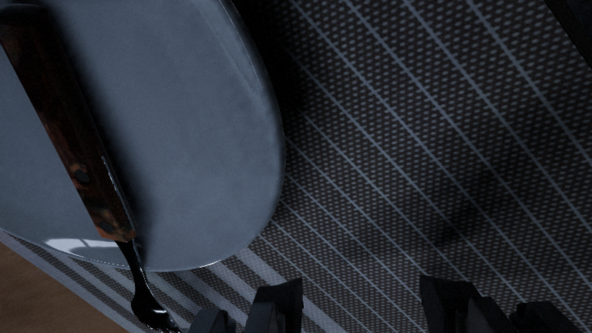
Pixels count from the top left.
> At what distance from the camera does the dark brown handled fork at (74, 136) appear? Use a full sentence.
Relative to the camera, the dark brown handled fork at (74, 136) sits at a depth of 210 millimetres.
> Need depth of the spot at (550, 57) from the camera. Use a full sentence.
From the lens, the spot at (550, 57) is about 151 millimetres away.
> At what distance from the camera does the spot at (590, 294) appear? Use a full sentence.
From the lens, the spot at (590, 294) is about 212 millimetres away.
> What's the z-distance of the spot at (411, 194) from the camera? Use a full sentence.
The distance from the camera to the spot at (411, 194) is 203 millimetres.
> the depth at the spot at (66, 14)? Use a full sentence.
The image puts the spot at (66, 14) at a depth of 187 millimetres.
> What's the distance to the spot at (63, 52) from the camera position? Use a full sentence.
In camera coordinates, the spot at (63, 52) has a depth of 195 millimetres.
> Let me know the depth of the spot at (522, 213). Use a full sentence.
The depth of the spot at (522, 213) is 194 millimetres.
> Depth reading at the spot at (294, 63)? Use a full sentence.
The depth of the spot at (294, 63) is 178 millimetres.
